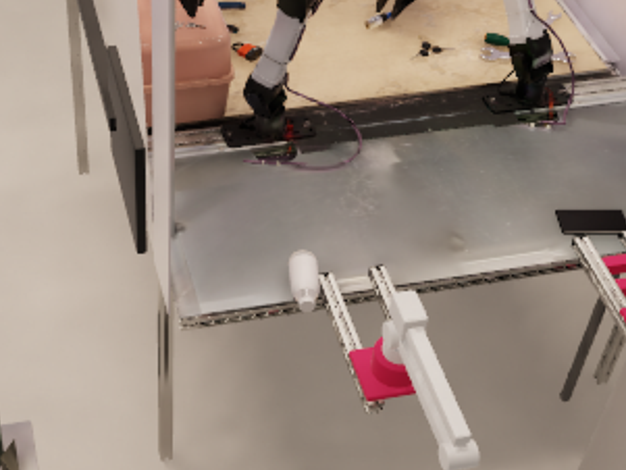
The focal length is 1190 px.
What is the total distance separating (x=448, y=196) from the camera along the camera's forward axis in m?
2.495

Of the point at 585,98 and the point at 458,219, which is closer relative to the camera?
the point at 458,219

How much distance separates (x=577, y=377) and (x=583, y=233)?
724mm

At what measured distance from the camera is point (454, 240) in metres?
2.402

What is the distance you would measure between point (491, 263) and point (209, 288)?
1.838 feet

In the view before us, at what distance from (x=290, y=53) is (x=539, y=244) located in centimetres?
63.0

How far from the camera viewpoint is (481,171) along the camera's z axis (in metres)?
2.561

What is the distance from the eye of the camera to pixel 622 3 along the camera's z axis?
2901 mm

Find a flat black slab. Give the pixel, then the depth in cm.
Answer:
(614, 227), 245.6 cm

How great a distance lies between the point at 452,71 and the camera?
2822 mm

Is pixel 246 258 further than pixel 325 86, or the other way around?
pixel 325 86

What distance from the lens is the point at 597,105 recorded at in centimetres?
276.4

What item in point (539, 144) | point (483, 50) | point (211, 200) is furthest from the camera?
point (483, 50)

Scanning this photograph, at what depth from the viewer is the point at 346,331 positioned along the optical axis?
2.183 metres

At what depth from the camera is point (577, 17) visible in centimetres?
306.2

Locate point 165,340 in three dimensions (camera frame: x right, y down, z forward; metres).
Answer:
(-0.321, 0.228, 2.572)

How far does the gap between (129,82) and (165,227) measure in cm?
30.2

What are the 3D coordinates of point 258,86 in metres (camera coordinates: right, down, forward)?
(-0.113, -0.308, 2.484)
